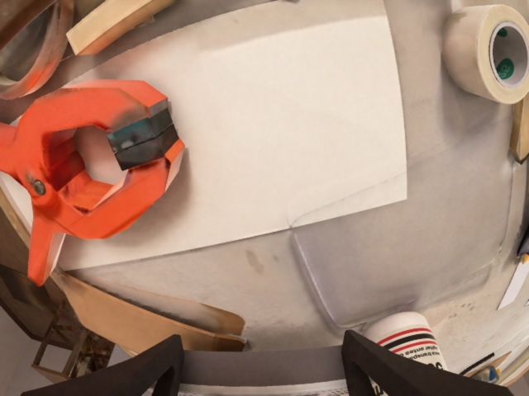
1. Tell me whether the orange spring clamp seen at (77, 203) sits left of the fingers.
yes
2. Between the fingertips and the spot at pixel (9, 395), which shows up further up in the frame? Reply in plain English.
The fingertips are further up in the frame.
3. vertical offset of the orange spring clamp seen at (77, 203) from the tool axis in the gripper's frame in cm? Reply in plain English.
Jog 6.2 centimeters up.
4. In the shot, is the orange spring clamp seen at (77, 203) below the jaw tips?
No.
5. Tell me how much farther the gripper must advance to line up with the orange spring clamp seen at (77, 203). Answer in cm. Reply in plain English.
Close to 0.6 centimeters.
